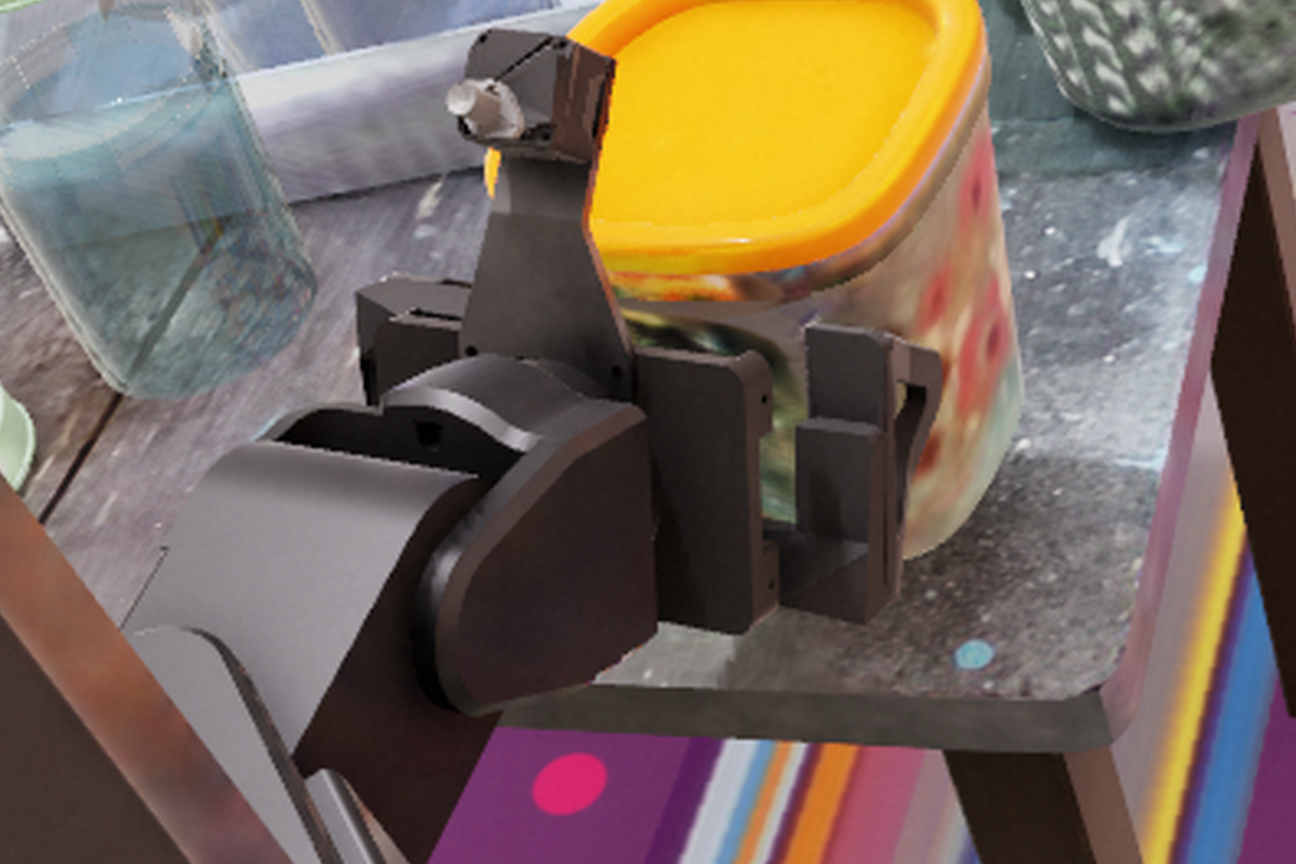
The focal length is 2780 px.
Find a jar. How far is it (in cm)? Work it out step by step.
Pixel: (96, 119)
Edges: (59, 26), (235, 379)
Span in pixels = sqrt((235 - 59)^2 + (379 - 26)^2) = 394 px
Real span: about 14.0 cm
Distance from the camera = focal length * real span / span in pixels = 2780 * 14.0 / 394 = 98.8 cm
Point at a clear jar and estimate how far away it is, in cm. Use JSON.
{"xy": [351, 11], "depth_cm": 99.7}
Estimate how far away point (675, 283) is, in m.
0.670
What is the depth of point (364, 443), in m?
0.618
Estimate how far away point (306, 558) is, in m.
0.562
